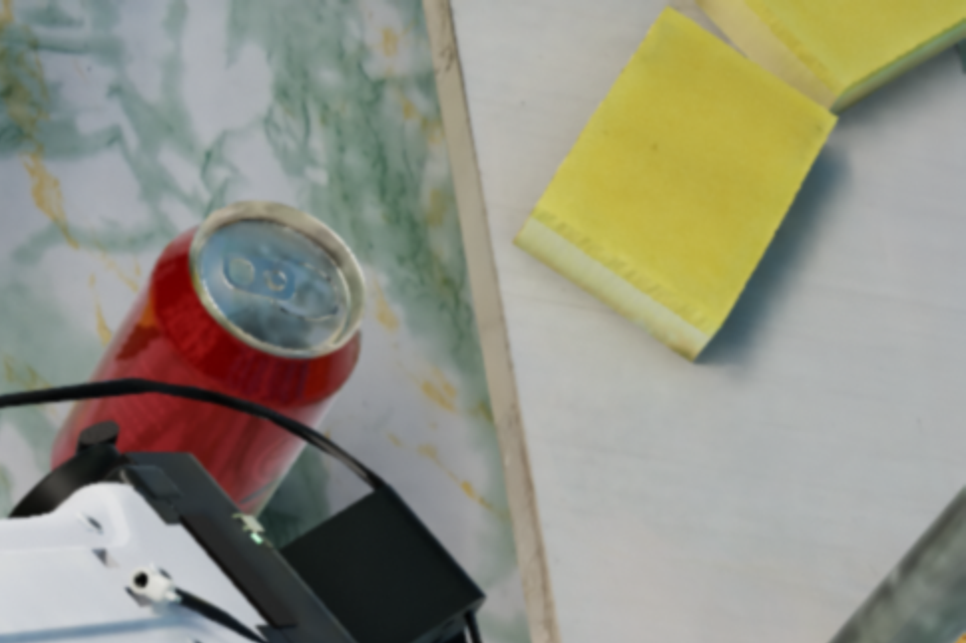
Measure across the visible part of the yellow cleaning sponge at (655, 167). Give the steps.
True size ≈ 6.8 cm
Edges: (587, 122), (768, 242)
Size in pixels = √((768 − 587)² + (242 − 122)²) = 217 px
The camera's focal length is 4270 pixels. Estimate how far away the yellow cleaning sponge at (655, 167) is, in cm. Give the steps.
Depth = focal length × true size ÷ size in pixels = 4270 × 6.8 ÷ 217 = 133.8 cm
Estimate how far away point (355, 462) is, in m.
1.01
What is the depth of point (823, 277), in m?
1.38
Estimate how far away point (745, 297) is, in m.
1.36
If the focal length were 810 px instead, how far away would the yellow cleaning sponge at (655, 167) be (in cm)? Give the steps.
Depth = focal length × true size ÷ size in pixels = 810 × 6.8 ÷ 217 = 25.4 cm
